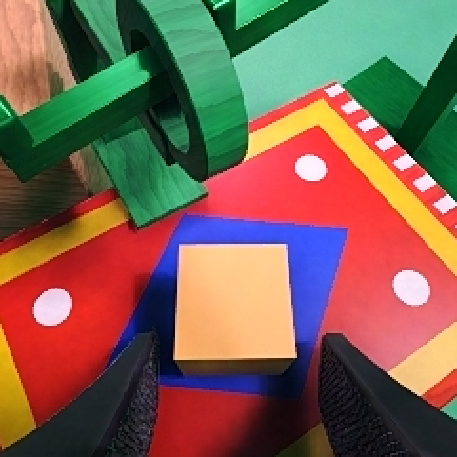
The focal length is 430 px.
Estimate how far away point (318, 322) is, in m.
0.137
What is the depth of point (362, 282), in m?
0.144
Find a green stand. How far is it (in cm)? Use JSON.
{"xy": [393, 98], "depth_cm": 25.9}
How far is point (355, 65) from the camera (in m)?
0.299
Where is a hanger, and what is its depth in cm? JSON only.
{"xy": [206, 138], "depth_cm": 6.3}
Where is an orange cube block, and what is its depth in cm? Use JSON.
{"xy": [244, 282], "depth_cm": 11.2}
